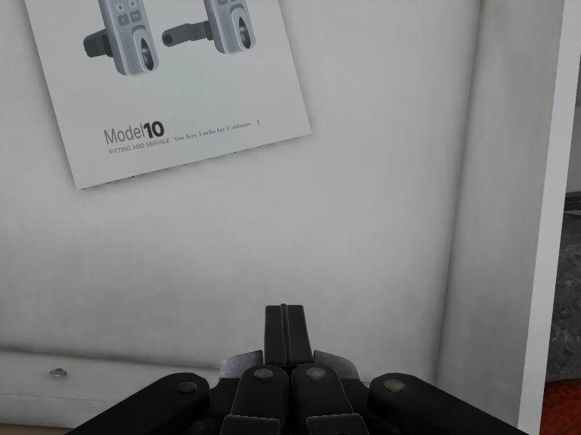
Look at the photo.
What's the range from the camera to the spot at pixel (467, 251)? -> 401 mm
How far apart are the spot at pixel (257, 168) and the spot at pixel (343, 289) in real space, point to point? -> 97 mm
Checking: how far is the spot at pixel (18, 248) from my camera right now? -> 354 mm
What is the distance between the camera and the spot at pixel (250, 340)? -> 388 mm
